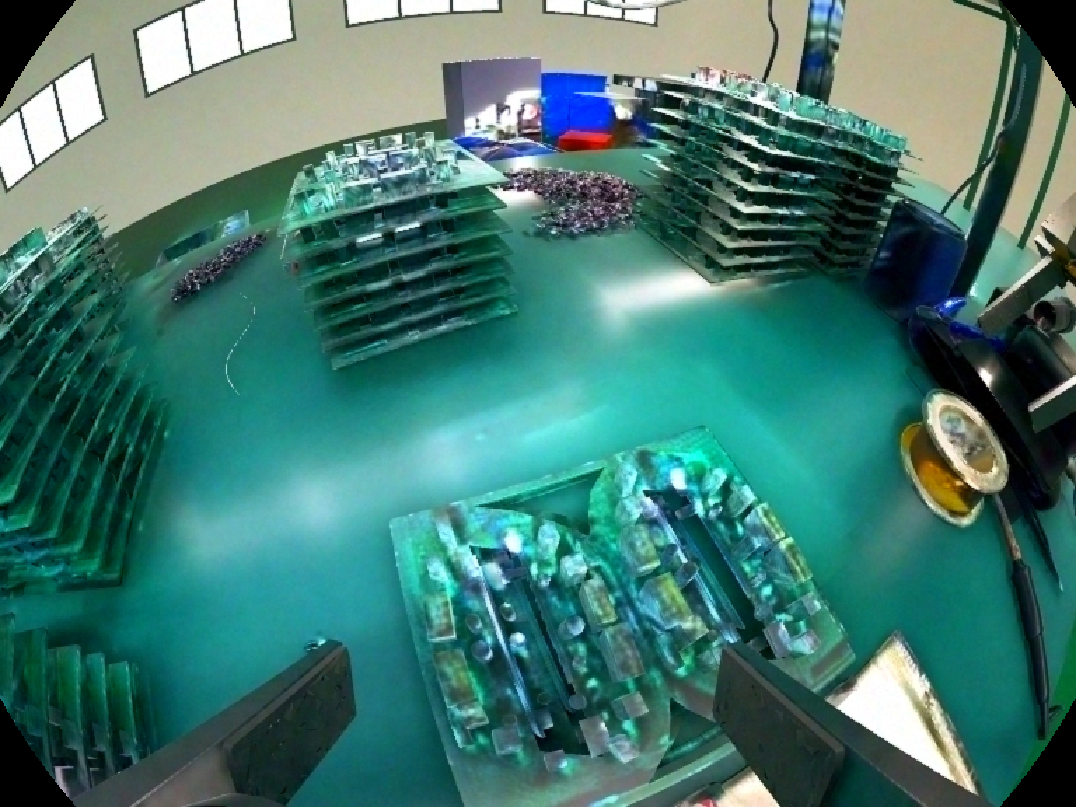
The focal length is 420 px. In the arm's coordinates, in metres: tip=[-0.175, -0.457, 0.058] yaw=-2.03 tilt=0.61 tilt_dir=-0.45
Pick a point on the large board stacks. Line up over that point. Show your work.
Large board stacks: pixel (768, 178)
Going straight down, the gripper lands at: (536, 708)
Gap right in the picture: about 0.209 m
Gap up in the picture: about 0.354 m
Picture right, in the arm's axes = (cos(yaw), sin(yaw)) = (cos(-2.03), sin(-2.03)) = (-0.443, -0.896)
Picture up, in the arm's axes = (-sin(yaw), cos(yaw)) = (0.896, -0.443)
Move = gap right * picture right + gap up * picture up = 0.209 * (-0.443, -0.896) + 0.354 * (0.896, -0.443) = (0.225, -0.344) m
Target = tip + move = (-0.175, -0.457) + (0.225, -0.344) = (0.050, -0.801) m
Length of the move = sqrt(0.225^2 + (-0.344)^2) = 0.411 m
Already lined up (within 0.02 m)? 0.411 >= 0.02, so no
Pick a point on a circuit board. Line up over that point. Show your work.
Circuit board: pixel (594, 617)
Going straight down, the gripper lands at: (536, 708)
Gap right in the picture: about 0.022 m
Gap up in the picture: about 0.034 m
Picture right, in the arm's axes = (cos(yaw), sin(yaw)) = (cos(-2.03), sin(-2.03)) = (-0.443, -0.896)
Picture up, in the arm's axes = (-sin(yaw), cos(yaw)) = (0.896, -0.443)
Move = gap right * picture right + gap up * picture up = 0.022 * (-0.443, -0.896) + 0.034 * (0.896, -0.443) = (0.021, -0.035) m
Target = tip + move = (-0.175, -0.457) + (0.021, -0.035) = (-0.154, -0.492) m
Length of the move = sqrt(0.021^2 + (-0.035)^2) = 0.041 m
Already lined up (within 0.02 m)? 0.041 >= 0.02, so no
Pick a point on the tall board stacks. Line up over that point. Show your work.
Tall board stacks: pixel (72, 398)
Going straight down, the gripper lands at: (536, 708)
Gap right in the picture: about -0.320 m
Gap up in the picture: about 0.106 m
Picture right, in the arm's axes = (cos(yaw), sin(yaw)) = (cos(-2.03), sin(-2.03)) = (-0.443, -0.896)
Picture up, in the arm's axes = (-sin(yaw), cos(yaw)) = (0.896, -0.443)
Move = gap right * picture right + gap up * picture up = -0.320 * (-0.443, -0.896) + 0.106 * (0.896, -0.443) = (0.237, 0.240) m
Target = tip + move = (-0.175, -0.457) + (0.237, 0.240) = (0.062, -0.217) m
Length of the move = sqrt(0.237^2 + 0.240^2) = 0.337 m
Already lined up (within 0.02 m)? 0.337 >= 0.02, so no
